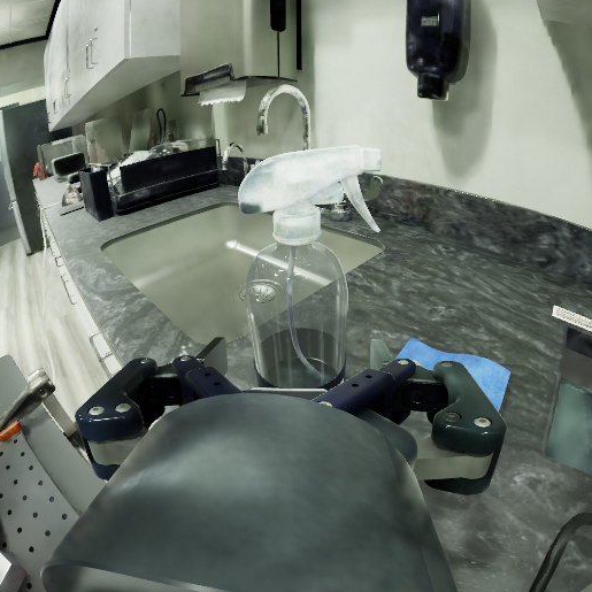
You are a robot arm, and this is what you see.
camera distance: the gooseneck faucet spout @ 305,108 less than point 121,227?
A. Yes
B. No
A
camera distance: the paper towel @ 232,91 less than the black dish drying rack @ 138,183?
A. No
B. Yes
B
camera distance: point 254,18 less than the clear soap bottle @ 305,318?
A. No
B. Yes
A
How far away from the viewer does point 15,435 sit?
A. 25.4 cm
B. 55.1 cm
A
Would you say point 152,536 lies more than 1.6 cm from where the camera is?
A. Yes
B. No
A
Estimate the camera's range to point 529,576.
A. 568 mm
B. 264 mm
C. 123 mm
C
